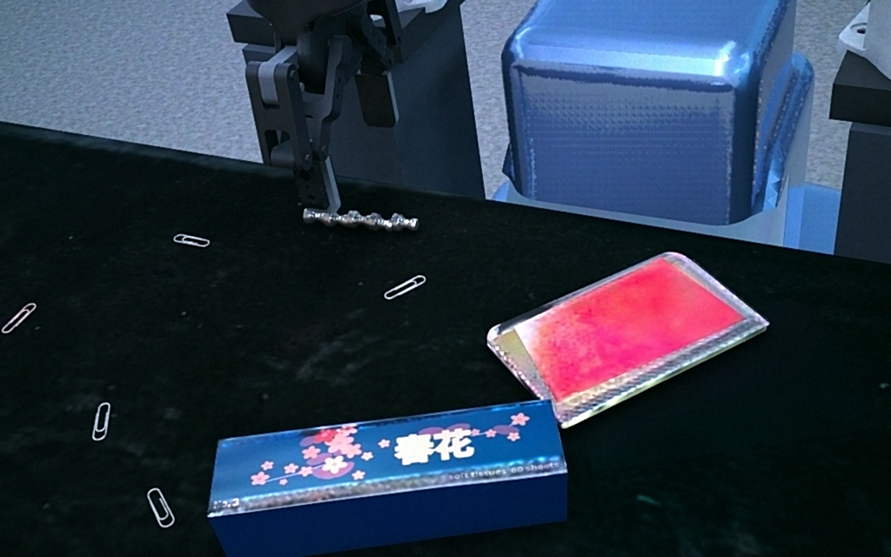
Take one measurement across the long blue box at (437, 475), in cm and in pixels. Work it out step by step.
True size ≈ 16.0 cm
Opposite edges: (208, 504), (564, 460)
Apparent size = √((564 − 208)² + (504 − 460)²) = 359 px
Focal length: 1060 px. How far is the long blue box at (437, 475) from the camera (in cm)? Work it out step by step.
Distance from the camera = focal length × true size / apparent size = 1060 × 16.0 / 359 = 47.2 cm
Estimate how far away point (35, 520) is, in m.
0.531
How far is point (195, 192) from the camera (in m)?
0.743
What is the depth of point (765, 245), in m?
0.617
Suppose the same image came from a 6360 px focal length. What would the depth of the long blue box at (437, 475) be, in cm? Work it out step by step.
Distance from the camera = focal length × true size / apparent size = 6360 × 16.0 / 359 = 283.5 cm
